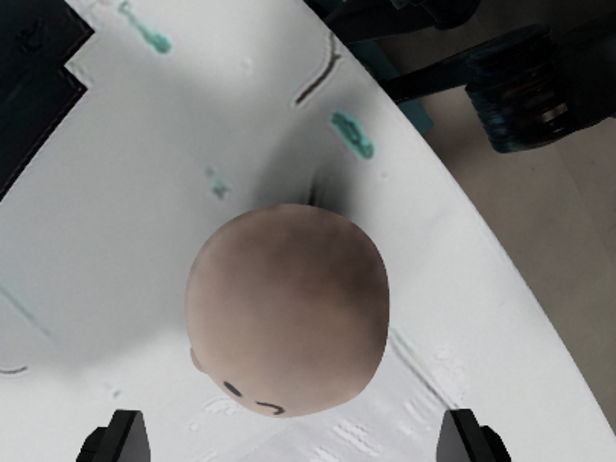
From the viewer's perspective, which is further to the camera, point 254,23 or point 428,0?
point 428,0

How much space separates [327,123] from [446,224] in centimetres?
7.8

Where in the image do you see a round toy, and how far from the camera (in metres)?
(312, 286), 0.176 metres

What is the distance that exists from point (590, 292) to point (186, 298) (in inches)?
46.04

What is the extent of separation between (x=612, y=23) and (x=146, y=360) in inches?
20.56

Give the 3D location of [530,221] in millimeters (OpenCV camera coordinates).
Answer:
(487, -31, 1035)

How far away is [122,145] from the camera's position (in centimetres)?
23.1

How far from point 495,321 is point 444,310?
0.106 ft

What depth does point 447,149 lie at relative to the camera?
0.985 meters

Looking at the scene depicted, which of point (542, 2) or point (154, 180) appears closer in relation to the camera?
point (154, 180)

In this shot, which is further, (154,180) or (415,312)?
(415,312)

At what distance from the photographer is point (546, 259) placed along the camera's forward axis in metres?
1.063

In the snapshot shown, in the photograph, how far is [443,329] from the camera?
266 millimetres

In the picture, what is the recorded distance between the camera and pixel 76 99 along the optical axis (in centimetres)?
22.2

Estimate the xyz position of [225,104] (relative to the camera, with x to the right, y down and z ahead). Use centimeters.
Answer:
(-3.8, -6.0, 22.8)

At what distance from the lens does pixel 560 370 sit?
0.279 metres

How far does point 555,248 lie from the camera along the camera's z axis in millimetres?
1056

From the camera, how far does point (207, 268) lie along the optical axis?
7.39 inches
